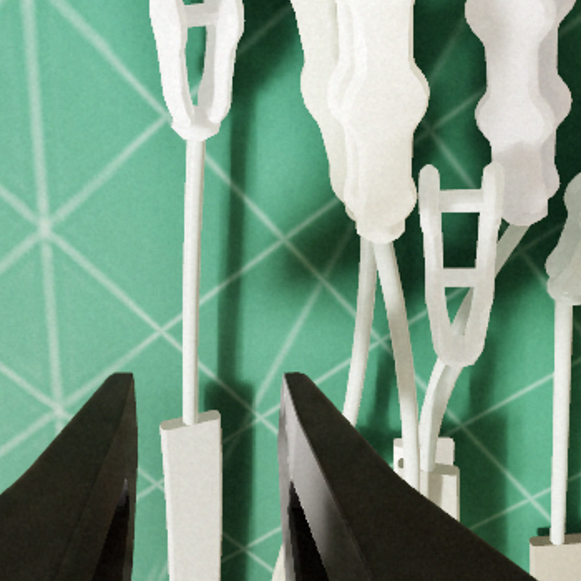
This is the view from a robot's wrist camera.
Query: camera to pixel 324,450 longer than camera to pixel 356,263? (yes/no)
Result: no
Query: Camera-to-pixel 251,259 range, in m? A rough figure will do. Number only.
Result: 0.12
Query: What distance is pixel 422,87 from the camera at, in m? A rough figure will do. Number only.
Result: 0.09
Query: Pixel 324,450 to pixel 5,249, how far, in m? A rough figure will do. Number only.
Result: 0.06
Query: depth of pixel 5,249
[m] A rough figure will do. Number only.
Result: 0.12
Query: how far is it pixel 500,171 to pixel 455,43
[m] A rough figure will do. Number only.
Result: 0.02
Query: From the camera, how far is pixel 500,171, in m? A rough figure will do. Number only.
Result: 0.10
